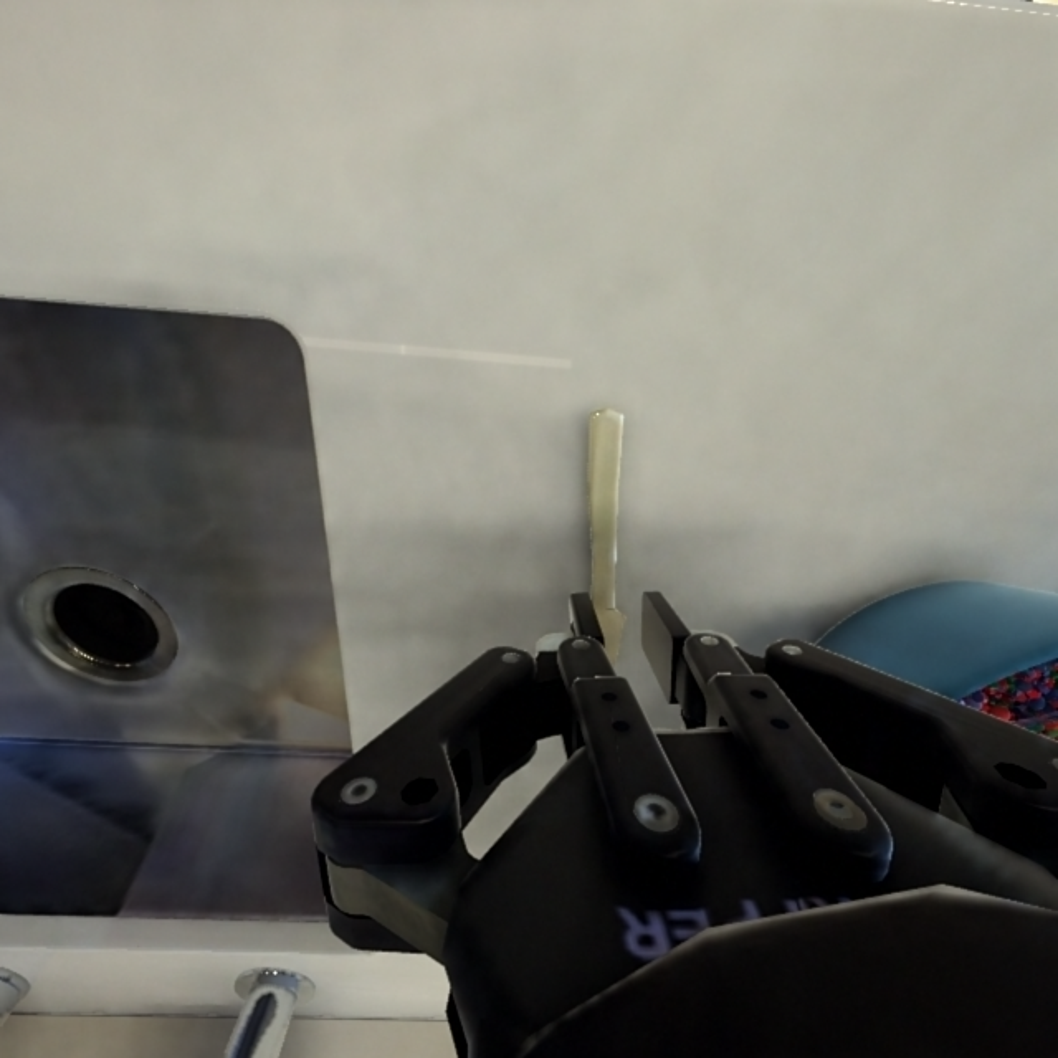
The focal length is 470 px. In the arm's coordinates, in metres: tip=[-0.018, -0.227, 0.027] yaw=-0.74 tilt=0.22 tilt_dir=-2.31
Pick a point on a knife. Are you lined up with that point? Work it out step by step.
Knife: pixel (604, 425)
Where the gripper would land: (603, 582)
Gap right in the image ≈ -0.001 m
Gap up in the image ≈ 0.064 m
Image right, in the arm's axes = (cos(yaw), sin(yaw)) = (cos(-0.74), sin(-0.74)) = (0.738, -0.674)
Image up, in the arm's axes = (-sin(yaw), cos(yaw)) = (0.674, 0.738)
Move = gap right · image right + gap up · image up = -0.001 · (0.738, -0.674) + 0.064 · (0.674, 0.738) = (0.042, 0.048) m
Target = tip + move = (-0.018, -0.227) + (0.042, 0.048) = (0.024, -0.179) m
Distance to move = √(0.042² + 0.048²) = 0.064 m
Lined up (within 0.02 m)? 0.064 ≥ 0.02, so no
